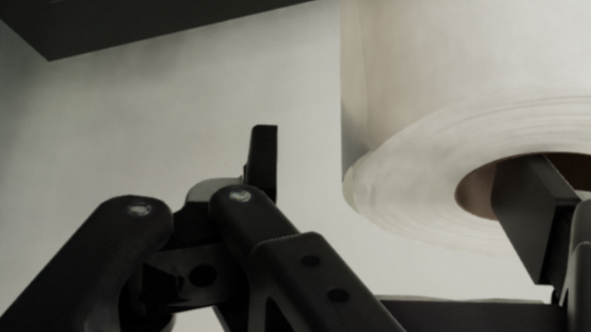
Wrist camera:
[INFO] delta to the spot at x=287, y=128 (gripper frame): Left 2.5 cm / down 13.0 cm / forward 33.6 cm
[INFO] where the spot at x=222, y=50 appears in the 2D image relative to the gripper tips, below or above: Above
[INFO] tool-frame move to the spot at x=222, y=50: Left 8.5 cm / down 8.9 cm / forward 42.8 cm
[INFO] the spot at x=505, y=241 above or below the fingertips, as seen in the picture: Below
